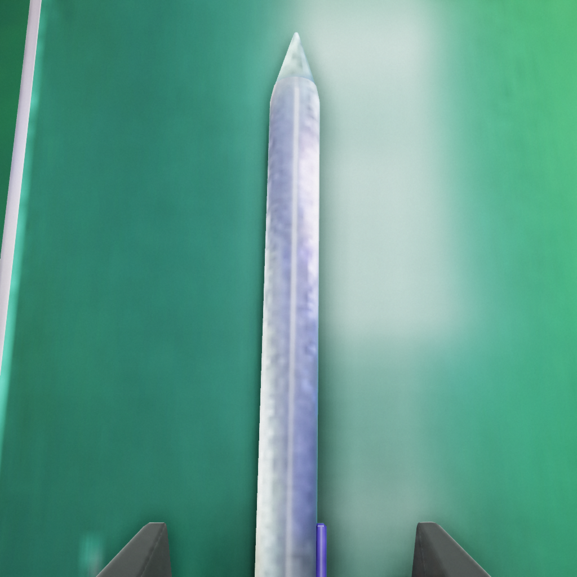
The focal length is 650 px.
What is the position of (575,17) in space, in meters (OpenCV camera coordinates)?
(0.066, -0.062, 0.149)

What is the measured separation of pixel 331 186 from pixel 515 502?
71 mm

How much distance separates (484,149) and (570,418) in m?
0.06

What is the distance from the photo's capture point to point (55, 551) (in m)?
0.12

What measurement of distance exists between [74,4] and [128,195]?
51 millimetres

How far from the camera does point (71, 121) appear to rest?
0.463 ft

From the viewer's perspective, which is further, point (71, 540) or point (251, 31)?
point (251, 31)

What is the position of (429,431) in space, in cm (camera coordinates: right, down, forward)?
(2.7, 2.7, 12.2)

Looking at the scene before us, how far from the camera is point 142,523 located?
0.12 m

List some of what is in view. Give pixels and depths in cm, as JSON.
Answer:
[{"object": "silver-blue pen", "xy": [297, 128], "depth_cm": 12.8}]

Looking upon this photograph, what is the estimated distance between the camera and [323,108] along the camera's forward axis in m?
0.14

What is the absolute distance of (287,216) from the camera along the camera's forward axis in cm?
12.3

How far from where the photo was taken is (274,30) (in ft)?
0.49

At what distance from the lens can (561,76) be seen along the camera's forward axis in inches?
5.69

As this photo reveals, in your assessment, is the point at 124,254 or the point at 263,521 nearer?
the point at 263,521

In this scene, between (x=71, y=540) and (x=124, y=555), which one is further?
(x=71, y=540)

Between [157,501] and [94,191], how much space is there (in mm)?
64

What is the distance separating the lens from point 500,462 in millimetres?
120
